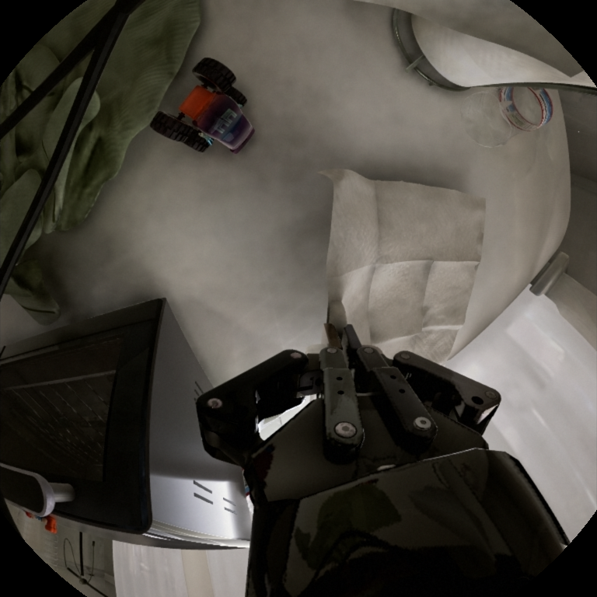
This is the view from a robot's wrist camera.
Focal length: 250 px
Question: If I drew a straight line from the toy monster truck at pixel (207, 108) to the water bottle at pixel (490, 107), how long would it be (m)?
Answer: 0.242

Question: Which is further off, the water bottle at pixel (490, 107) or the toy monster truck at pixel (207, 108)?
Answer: water bottle

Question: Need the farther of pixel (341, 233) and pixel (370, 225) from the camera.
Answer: pixel (370, 225)

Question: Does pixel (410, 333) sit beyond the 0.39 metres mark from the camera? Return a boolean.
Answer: false

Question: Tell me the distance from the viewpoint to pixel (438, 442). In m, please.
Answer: 0.063

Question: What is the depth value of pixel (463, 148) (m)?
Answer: 0.206

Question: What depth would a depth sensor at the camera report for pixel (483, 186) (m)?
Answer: 0.237

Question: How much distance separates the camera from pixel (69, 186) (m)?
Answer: 0.137

